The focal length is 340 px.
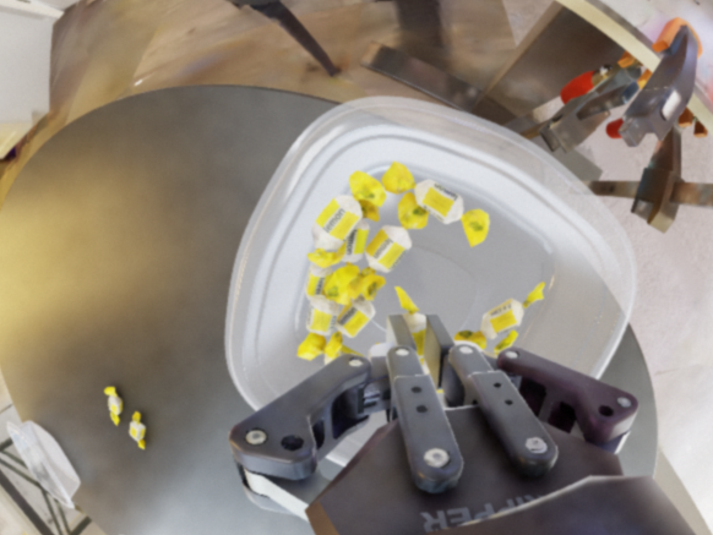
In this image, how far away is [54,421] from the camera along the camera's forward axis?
1.133ft

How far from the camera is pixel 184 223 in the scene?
0.660ft

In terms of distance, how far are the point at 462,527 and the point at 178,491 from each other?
41.3 cm

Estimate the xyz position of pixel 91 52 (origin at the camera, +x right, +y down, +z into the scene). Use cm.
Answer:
(-115.2, -94.3, 94.0)

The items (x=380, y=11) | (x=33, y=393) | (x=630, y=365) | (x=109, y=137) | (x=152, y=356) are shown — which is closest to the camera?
(x=630, y=365)

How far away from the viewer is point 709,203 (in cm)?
13.5

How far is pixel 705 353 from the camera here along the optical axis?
792 mm

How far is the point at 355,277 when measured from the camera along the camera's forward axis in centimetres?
17.6

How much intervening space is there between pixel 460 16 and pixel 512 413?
101.1 centimetres

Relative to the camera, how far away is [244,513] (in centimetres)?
28.1

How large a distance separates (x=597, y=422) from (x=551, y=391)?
0.03 m

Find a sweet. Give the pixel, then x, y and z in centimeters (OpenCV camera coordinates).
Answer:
(388,244), at (1.6, -1.1, 16.4)

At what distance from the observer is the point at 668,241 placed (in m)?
0.75

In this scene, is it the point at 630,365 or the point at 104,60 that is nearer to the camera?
the point at 630,365

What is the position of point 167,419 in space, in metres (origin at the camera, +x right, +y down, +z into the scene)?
(-0.176, 0.141, 0.259)

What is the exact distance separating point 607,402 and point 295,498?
0.10 metres

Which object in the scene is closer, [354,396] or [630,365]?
[354,396]

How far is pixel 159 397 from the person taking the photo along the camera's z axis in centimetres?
25.2
